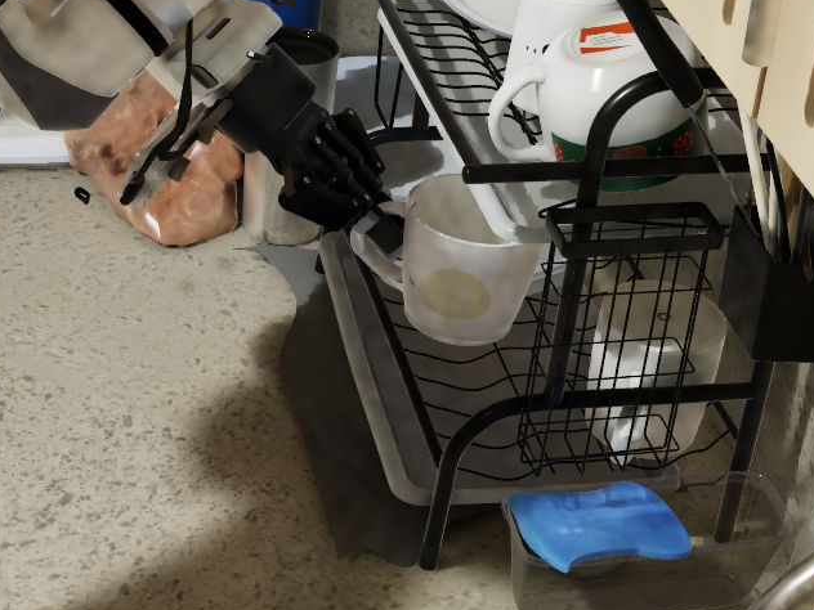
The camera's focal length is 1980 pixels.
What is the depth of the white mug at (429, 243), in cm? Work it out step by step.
True span ≈ 13.2 cm
Edges: (381, 203), (515, 316)
Span in pixels = sqrt((515 - 381)^2 + (316 - 203)^2) = 175 px
Distance = focal length * true span / span in pixels = 1980 * 13.2 / 175 = 149.3 cm
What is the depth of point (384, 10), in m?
1.488
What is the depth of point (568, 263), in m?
1.327
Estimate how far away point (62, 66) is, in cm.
130.9
